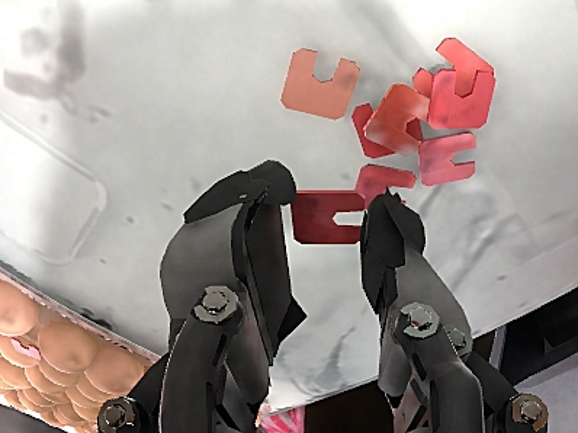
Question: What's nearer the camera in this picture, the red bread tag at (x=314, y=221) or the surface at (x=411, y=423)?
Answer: surface at (x=411, y=423)

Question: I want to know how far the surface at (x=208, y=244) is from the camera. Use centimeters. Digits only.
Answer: 8

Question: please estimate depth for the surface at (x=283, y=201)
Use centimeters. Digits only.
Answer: 9

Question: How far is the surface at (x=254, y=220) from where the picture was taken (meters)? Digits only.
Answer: 0.09

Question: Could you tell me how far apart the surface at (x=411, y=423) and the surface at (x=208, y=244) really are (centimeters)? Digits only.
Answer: 6

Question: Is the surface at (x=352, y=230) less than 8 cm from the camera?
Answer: No.

